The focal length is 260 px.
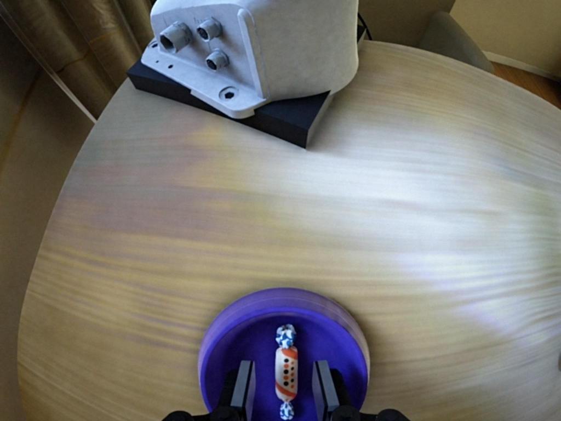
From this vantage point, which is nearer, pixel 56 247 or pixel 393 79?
pixel 56 247

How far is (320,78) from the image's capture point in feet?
0.599

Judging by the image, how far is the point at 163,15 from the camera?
0.523 ft

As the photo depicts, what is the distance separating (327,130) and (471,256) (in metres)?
0.169

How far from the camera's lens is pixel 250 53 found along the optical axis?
148mm

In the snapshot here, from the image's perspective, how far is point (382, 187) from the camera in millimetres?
200

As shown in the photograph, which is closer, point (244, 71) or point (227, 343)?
point (227, 343)

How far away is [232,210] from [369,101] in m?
0.166

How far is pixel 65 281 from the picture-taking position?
0.175 meters

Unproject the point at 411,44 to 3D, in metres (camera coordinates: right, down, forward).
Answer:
(0.456, -0.580, 0.698)

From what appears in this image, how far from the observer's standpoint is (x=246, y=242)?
0.615ft

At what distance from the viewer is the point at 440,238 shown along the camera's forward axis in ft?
0.611

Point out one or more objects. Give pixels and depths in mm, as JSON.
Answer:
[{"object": "candy", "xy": [284, 360], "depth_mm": 144}]

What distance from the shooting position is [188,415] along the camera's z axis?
80 mm

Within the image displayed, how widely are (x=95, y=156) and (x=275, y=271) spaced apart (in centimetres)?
21.0

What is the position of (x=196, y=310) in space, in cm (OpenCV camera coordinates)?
(-6.0, 7.2, 17.2)

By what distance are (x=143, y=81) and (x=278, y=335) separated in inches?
10.15

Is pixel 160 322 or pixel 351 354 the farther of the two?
pixel 160 322
